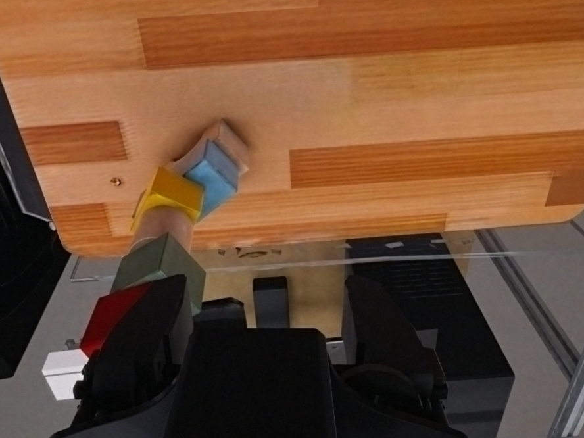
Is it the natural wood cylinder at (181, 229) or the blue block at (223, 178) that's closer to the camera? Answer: The natural wood cylinder
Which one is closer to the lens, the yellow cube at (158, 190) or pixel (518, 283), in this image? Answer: The yellow cube at (158, 190)
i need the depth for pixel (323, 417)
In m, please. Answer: Around 0.085 m
